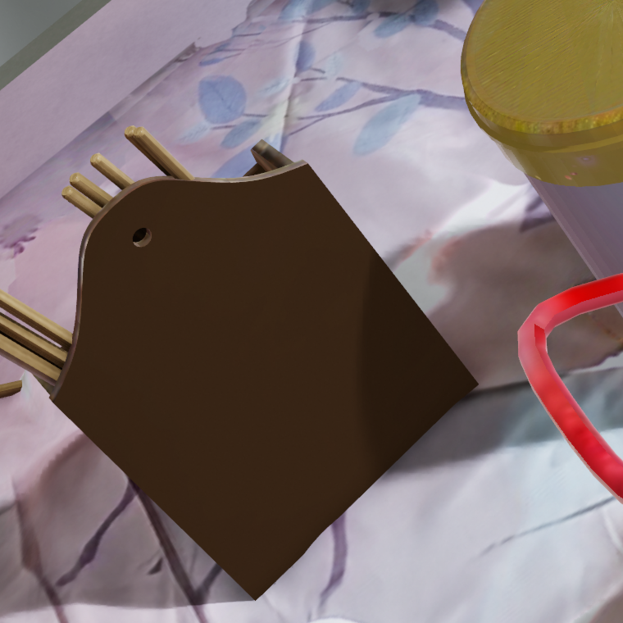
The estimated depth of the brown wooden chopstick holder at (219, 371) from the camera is 78.1 cm.
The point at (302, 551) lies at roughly 84.3 cm from the camera.
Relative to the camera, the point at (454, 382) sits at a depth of 84.6 cm.
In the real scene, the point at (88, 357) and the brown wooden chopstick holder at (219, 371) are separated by 6.0 cm, point to point.
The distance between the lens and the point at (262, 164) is 82.1 cm.
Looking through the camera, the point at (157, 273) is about 74.7 cm away.
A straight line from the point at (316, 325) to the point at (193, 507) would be 9.3 cm long.
